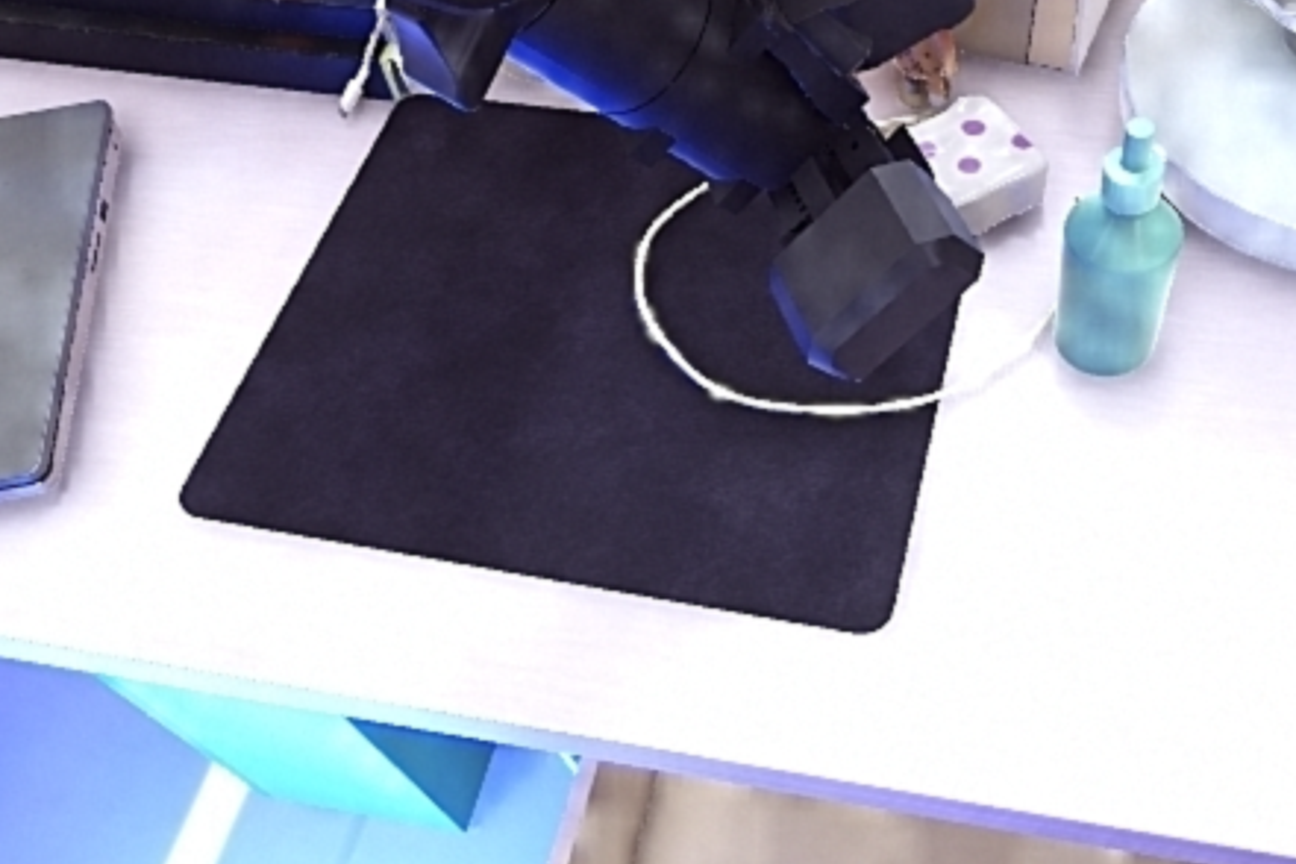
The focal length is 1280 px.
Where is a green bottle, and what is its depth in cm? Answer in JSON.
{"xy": [1124, 286], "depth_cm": 47.3}
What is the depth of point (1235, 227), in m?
0.54
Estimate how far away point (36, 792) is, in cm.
128.0
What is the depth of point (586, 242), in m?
0.58
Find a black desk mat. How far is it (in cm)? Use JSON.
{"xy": [436, 292], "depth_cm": 57.6}
